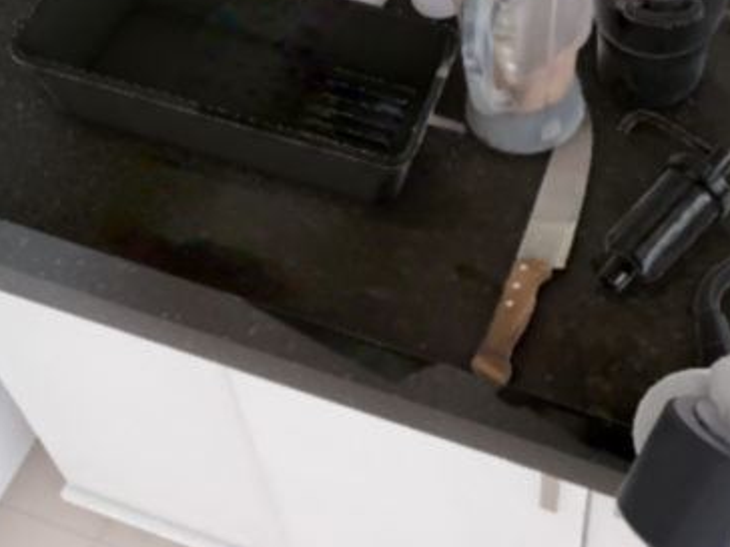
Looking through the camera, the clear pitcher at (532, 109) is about 1.27 m away.
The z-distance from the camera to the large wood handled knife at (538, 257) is 1.24 m.
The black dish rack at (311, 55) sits 1.40 m from the camera.
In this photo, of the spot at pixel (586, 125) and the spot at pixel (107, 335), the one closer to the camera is the spot at pixel (586, 125).
